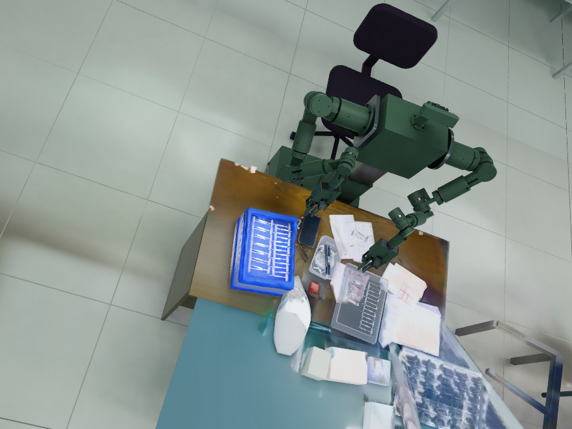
### distance camera the large white paper seen at (423, 325)
Approximately 2.54 m.

### I'd like the distance from the camera to the spot at (466, 181).
The camera is 2.38 m from the spot at (466, 181).

### is the spot at (404, 421) behind the spot at (363, 69) depth-wise
No.

### How far away does the spot at (407, 306) sit from the point where this was shot?
2.54 m, roughly.

### 1.1 m: is the spot at (428, 127) farther than that from the camera?
Yes.

### In this picture, how far from the camera is the spot at (191, 258)?
I'd estimate 2.52 m.

### please estimate depth for the spot at (418, 312)
Somewhere near 2.56 m.

### In three-dimensional space, how far apart are the spot at (428, 127) and the large white paper seen at (423, 325)?
Somewhere around 0.94 m.

